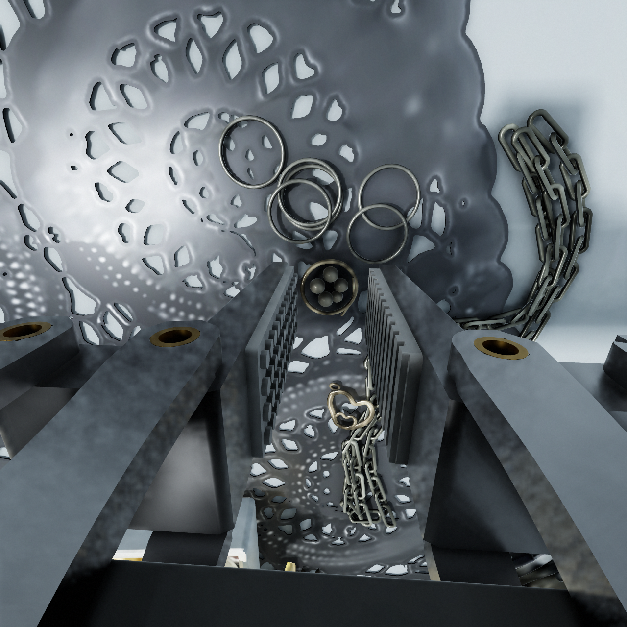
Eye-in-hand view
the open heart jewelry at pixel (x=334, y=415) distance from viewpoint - 143 millimetres.
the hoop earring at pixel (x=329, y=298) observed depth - 122 millimetres.
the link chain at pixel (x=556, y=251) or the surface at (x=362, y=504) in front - The link chain at pixel (x=556, y=251).
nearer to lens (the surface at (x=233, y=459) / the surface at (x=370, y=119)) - The surface at (x=233, y=459).
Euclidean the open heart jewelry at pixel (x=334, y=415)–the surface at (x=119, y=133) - 125 millimetres.
